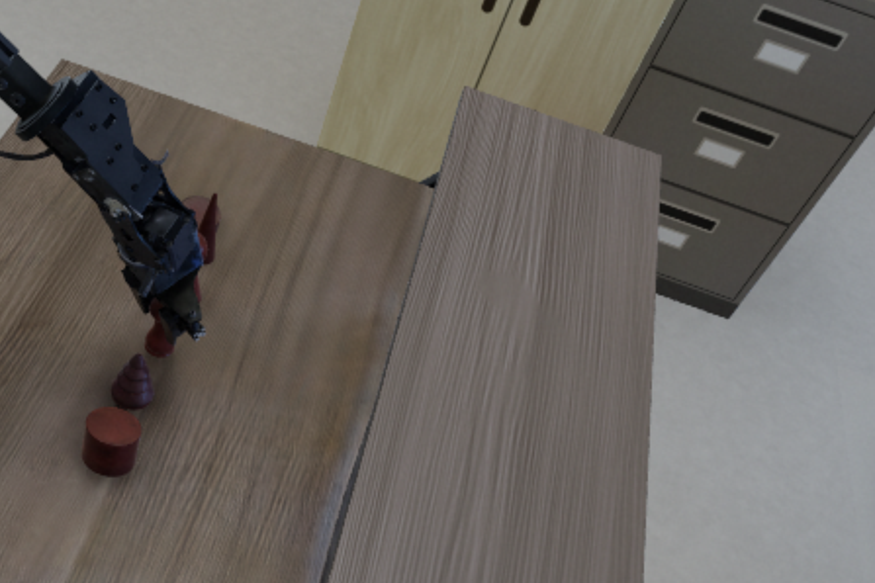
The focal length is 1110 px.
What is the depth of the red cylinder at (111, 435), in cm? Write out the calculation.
Physical span: about 5.4 cm
Edge pixels: (106, 477), (116, 407)
Span in the image = sqrt((116 - 106)^2 + (477 - 407)^2) = 71 px
Distance from the camera = focal length * physical span / span in the image = 1110 * 5.4 / 71 = 84.4 cm
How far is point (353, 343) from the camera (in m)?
0.987
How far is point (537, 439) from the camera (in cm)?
78.7
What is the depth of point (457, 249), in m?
0.904
